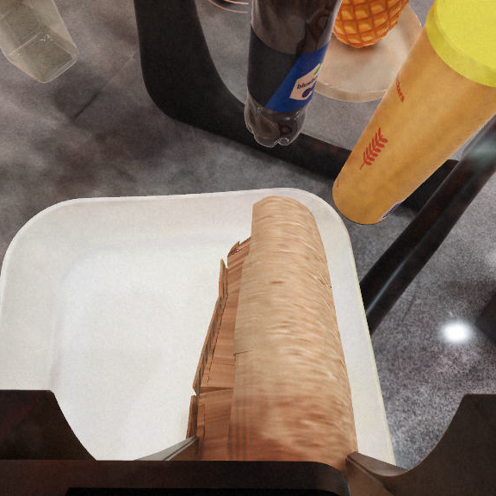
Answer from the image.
how far sideways is the yellow chips can seen at (426,86) from the tool tip
Answer:
Right 98 millimeters
how far sideways is the dark cola bottle seen at (280,73) from the tool tip
Answer:
Right 16 millimeters
Does the TCP fall short of the dark cola bottle seen at (280,73) after 400 millimeters along its heading?
Answer:
No
As the gripper's camera sees it, which way, up or down, to aim at the yellow chips can seen at (426,86)?
Answer:
Up
gripper pushed 190 millimeters where it points... still short of the yellow chips can seen at (426,86)?
Answer:
No
